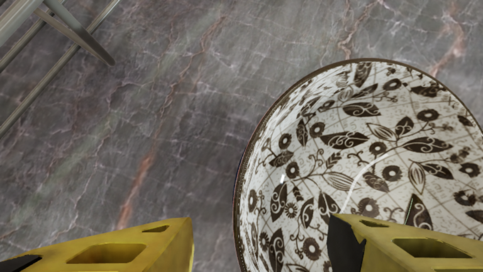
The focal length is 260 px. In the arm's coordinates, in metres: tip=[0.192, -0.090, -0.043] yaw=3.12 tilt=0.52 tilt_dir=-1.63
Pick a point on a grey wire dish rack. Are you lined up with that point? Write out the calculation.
Grey wire dish rack: at (8, 28)
Spot straight below the gripper: (252, 214)
Offset right in the picture ≈ -0.078 m
Offset up in the picture ≈ 0.062 m
Picture right, in the arm's axes = (cos(yaw), sin(yaw)) = (cos(3.12), sin(3.12)) = (-1.000, 0.022)
Picture up, in the arm's axes = (-sin(yaw), cos(yaw)) = (-0.022, -1.000)
Move = offset right · picture right + offset up · picture up = -0.078 · (-1.000, 0.022) + 0.062 · (-0.022, -1.000) = (0.077, -0.064) m
New position = tip + move = (0.192, -0.090) + (0.077, -0.064) = (0.269, -0.154) m
Distance to move = √(0.077² + (-0.064)²) = 0.100 m
Lined up (within 0.02 m)? 0.100 ≥ 0.02, so no
